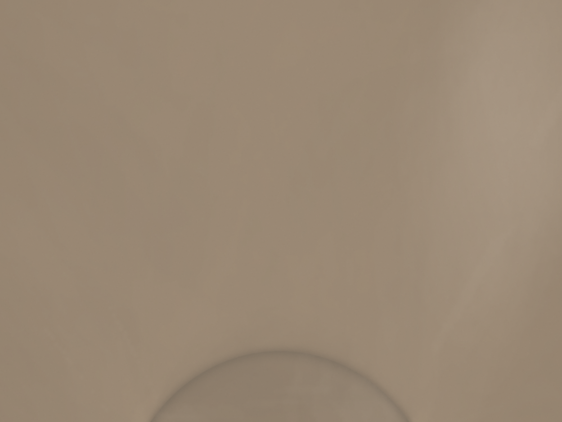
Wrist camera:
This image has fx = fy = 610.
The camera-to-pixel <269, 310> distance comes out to 10.4 cm.
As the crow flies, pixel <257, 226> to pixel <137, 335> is 2.5 cm.
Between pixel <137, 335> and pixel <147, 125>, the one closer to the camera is pixel <147, 125>.
